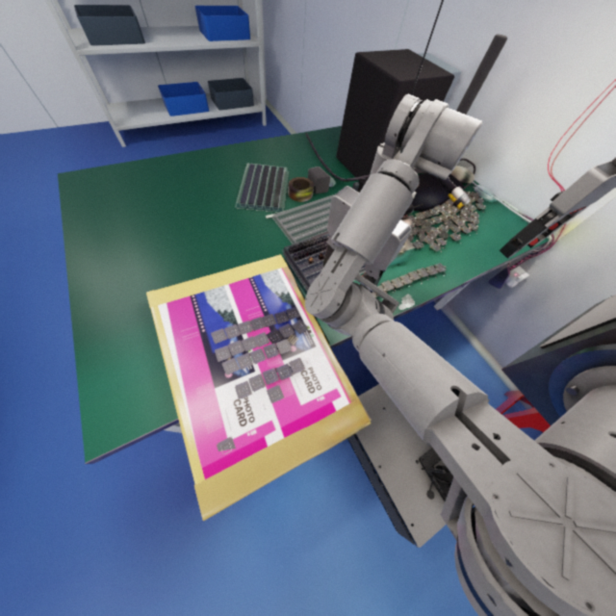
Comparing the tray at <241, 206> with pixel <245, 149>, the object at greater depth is pixel <245, 149>.
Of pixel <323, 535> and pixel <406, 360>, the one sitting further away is pixel <323, 535>.
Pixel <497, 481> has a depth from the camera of 18 cm.
